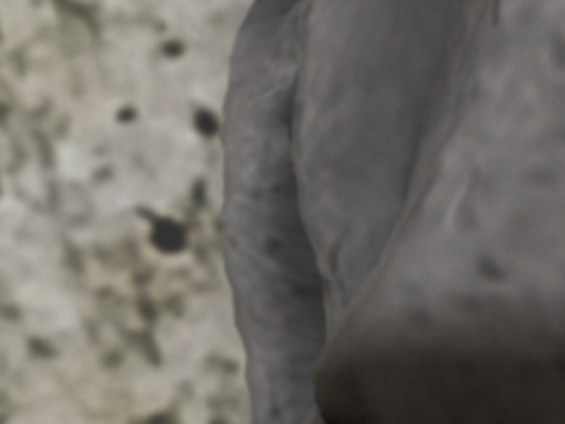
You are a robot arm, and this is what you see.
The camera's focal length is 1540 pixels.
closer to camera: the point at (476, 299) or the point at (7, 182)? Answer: the point at (476, 299)
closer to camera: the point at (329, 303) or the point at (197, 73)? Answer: the point at (329, 303)
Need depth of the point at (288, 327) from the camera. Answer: 6.9 inches
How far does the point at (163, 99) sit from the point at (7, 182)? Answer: 0.9 inches
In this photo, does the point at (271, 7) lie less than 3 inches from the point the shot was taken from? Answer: no
